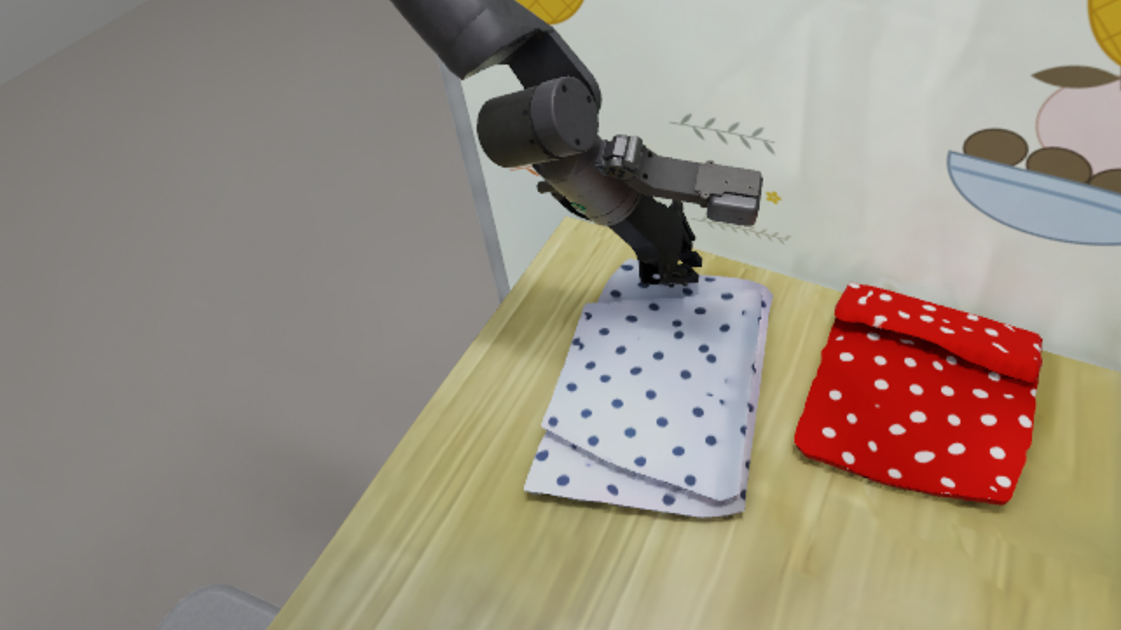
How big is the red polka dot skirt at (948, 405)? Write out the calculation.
Physical size ≈ 19.0 cm
Opposite edges: (818, 368), (1033, 429)
Size in the image = √((1033 − 818)² + (429 − 368)²) = 223 px
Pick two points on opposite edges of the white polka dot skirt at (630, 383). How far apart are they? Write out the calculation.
Physical size ≈ 18.2 cm
Opposite edges: (560, 373), (757, 403)
Size in the image = √((757 − 560)² + (403 − 373)²) = 199 px
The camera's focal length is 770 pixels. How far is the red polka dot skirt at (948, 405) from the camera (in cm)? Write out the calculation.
Depth = focal length × physical size ÷ size in the image = 770 × 19.0 ÷ 223 = 65.6 cm
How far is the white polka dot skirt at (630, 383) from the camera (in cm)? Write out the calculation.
Depth = focal length × physical size ÷ size in the image = 770 × 18.2 ÷ 199 = 70.4 cm
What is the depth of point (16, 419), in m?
1.58
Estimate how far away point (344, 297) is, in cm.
180.1
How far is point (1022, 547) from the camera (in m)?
0.62
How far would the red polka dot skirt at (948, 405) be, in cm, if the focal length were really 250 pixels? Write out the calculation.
Depth = focal length × physical size ÷ size in the image = 250 × 19.0 ÷ 223 = 21.3 cm
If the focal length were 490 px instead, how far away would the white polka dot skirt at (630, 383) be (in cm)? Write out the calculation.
Depth = focal length × physical size ÷ size in the image = 490 × 18.2 ÷ 199 = 44.8 cm
